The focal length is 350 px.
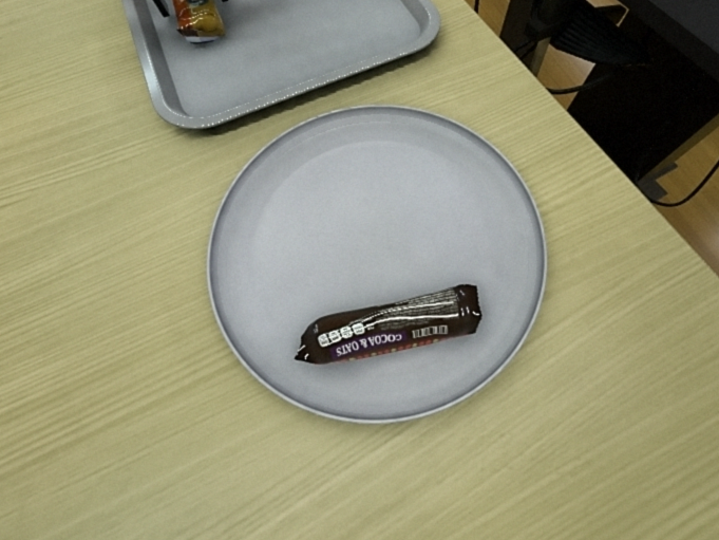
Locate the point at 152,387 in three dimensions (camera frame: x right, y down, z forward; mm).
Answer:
(-146, 81, 275)

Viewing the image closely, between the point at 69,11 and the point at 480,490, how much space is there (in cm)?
64.1

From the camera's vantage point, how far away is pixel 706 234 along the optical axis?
0.957 m

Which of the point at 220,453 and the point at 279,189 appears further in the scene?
the point at 279,189

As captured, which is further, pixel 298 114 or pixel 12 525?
pixel 298 114

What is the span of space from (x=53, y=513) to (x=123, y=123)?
0.319 metres

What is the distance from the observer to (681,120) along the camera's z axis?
0.686 metres

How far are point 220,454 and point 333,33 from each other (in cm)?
40.4

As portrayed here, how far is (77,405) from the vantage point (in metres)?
0.277

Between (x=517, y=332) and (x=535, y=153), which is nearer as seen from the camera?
(x=517, y=332)

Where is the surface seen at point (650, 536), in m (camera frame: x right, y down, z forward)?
(0.182, 0.162, 0.214)

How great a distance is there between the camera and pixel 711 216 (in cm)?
97.2

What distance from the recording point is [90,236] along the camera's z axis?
1.045 feet

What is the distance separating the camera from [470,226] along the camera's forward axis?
282mm

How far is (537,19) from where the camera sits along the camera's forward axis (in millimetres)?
330

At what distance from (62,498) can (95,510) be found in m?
0.025

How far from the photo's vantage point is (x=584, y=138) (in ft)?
0.979

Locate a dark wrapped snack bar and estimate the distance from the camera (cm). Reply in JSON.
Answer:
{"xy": [445, 320], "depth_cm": 24.0}
